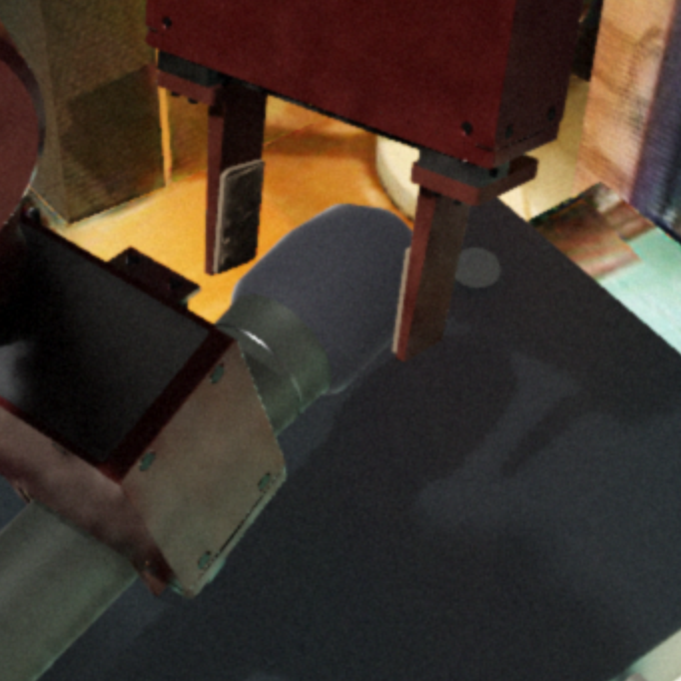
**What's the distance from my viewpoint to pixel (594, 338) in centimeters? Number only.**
69.4

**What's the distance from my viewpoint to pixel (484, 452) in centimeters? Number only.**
65.1

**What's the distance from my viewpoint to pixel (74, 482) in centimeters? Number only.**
38.9

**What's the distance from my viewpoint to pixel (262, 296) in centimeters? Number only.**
55.0

